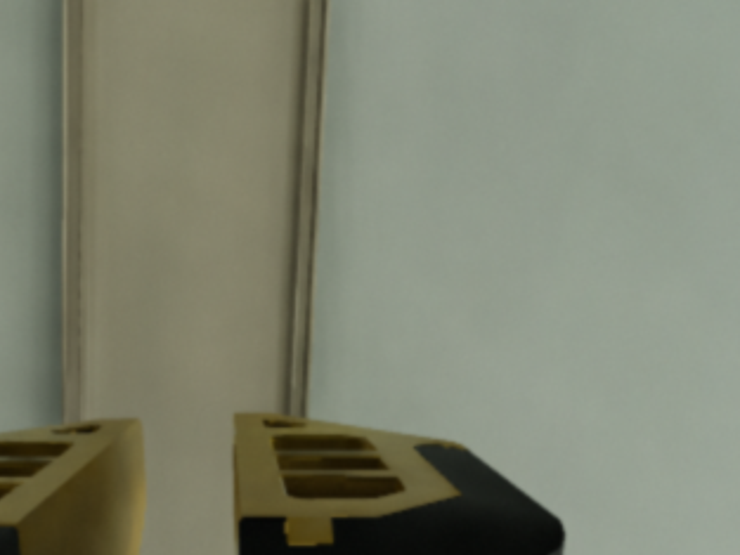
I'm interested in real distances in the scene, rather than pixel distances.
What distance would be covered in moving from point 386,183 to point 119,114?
60 millimetres

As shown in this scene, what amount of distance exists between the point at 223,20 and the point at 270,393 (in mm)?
84

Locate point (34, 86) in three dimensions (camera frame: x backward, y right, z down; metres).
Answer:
(-0.220, -0.071, -0.040)

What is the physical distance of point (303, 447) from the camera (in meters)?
0.126

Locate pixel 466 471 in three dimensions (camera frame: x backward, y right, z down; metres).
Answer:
(-0.106, 0.009, 0.019)

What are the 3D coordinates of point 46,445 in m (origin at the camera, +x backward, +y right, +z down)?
(-0.123, -0.038, 0.019)

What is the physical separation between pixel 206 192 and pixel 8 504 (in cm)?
14.4

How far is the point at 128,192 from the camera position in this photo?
22.7cm

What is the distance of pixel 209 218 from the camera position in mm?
231

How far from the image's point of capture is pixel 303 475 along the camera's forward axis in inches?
4.04

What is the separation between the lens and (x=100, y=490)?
11.7cm

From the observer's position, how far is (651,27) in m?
0.238

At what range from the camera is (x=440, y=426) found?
0.837ft

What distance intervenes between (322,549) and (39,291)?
0.166 m

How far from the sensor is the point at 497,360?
0.830 ft

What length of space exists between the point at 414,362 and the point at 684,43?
0.092 meters

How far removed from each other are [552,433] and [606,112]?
76mm

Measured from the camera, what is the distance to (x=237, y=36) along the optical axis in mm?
222
